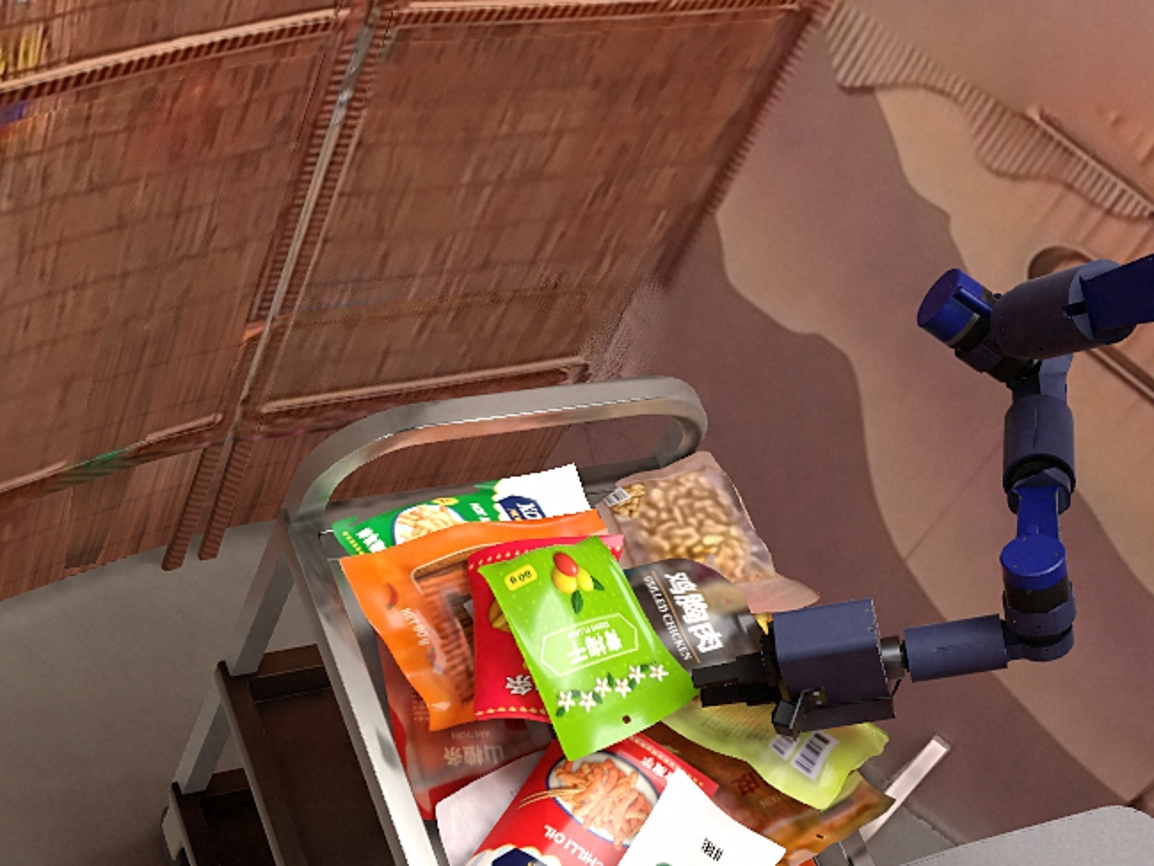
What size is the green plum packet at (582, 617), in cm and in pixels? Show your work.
Real size: about 17.8 cm
Opposite edges: (549, 546), (637, 732)
Size in pixels = sqrt((637 - 549)^2 + (732 - 546)^2) = 206 px
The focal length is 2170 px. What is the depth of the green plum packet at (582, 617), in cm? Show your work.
Distance = focal length * real size / size in pixels = 2170 * 17.8 / 206 = 187.5 cm
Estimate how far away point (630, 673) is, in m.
1.84
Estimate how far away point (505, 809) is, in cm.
183.5
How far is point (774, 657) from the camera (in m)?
1.80
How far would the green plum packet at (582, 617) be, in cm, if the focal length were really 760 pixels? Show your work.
Distance = focal length * real size / size in pixels = 760 * 17.8 / 206 = 65.7 cm
